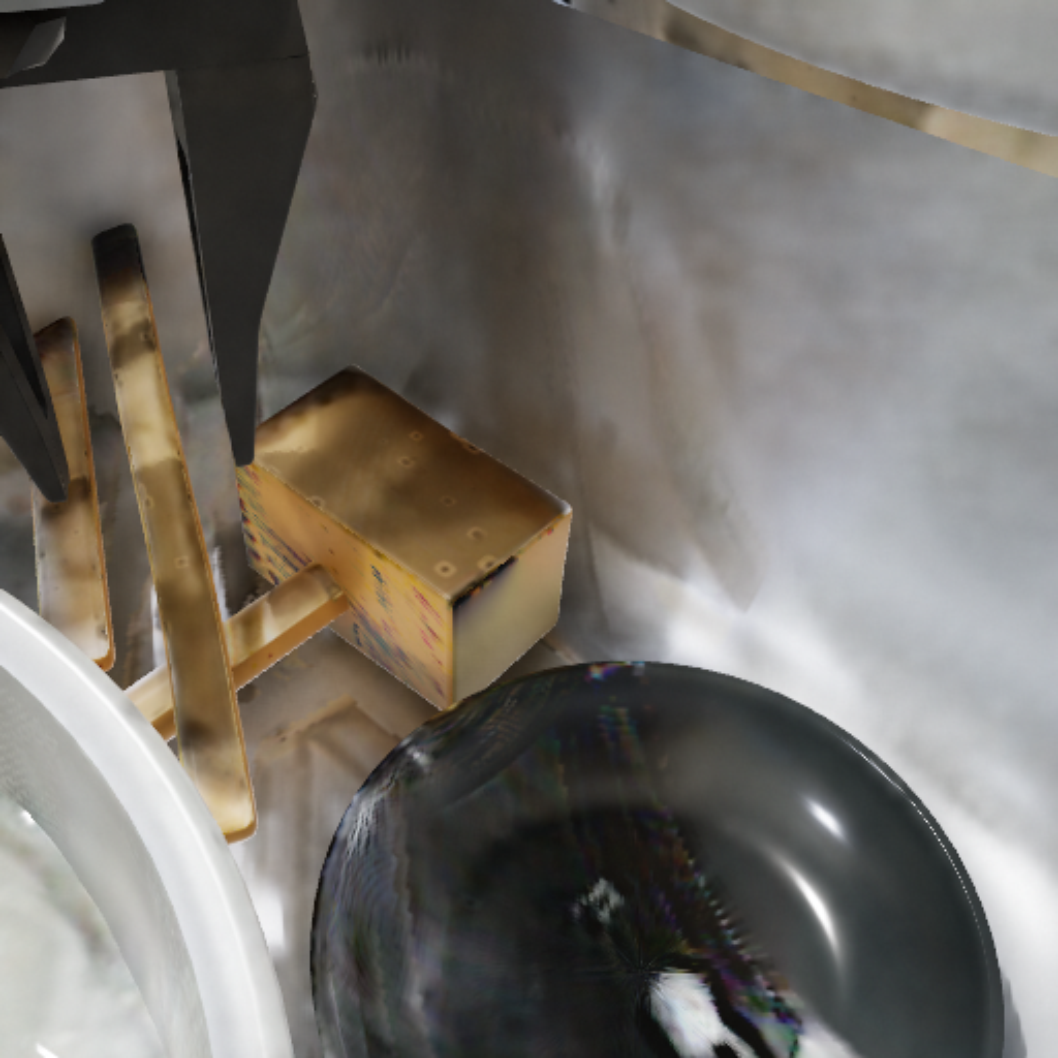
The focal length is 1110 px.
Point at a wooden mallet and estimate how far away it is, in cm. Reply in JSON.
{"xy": [451, 527], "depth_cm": 24.3}
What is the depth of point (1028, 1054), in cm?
20.4
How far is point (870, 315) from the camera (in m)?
0.217
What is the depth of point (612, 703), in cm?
24.2
